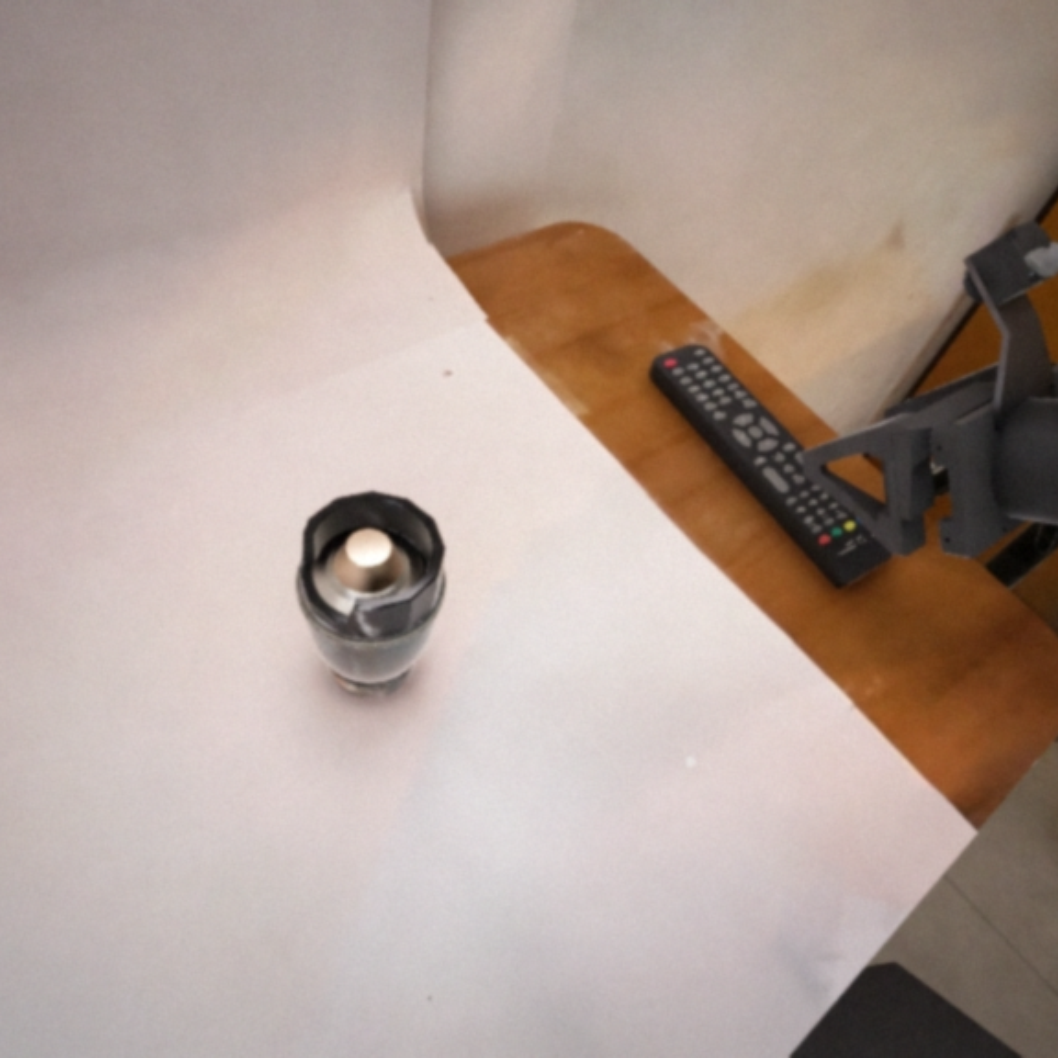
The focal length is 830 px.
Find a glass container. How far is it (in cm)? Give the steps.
Position in the image: (395, 638)
Endpoints: (296, 594), (444, 594)
Span in the image = 444 - 296 = 148 px
True span: about 6.0 cm
Depth = focal length * true span / span in the image = 830 * 6.0 / 148 = 33.6 cm
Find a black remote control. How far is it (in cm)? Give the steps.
Position in the image: (805, 517)
Endpoints: (671, 350), (868, 572)
Span in the image = sqrt((868 - 671)^2 + (572 - 350)^2) = 297 px
True span: about 19.7 cm
Depth = focal length * true span / span in the image = 830 * 19.7 / 297 = 55.1 cm
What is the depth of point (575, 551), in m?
0.477
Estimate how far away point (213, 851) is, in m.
0.351
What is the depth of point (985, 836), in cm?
122.2
